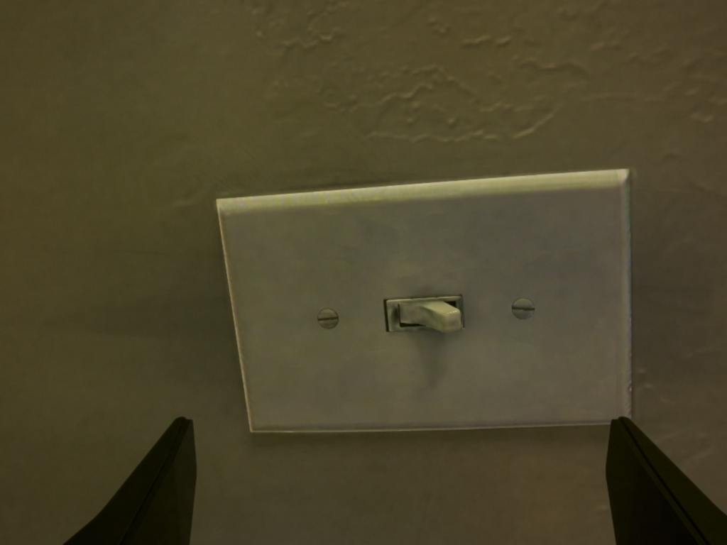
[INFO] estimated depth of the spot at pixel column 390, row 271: 9.3 in
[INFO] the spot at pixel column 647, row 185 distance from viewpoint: 8.7 in
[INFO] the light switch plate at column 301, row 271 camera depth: 9.4 in
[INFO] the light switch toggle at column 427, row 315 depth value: 9.1 in
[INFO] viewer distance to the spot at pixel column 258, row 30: 8.9 in
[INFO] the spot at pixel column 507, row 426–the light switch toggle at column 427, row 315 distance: 1.8 in
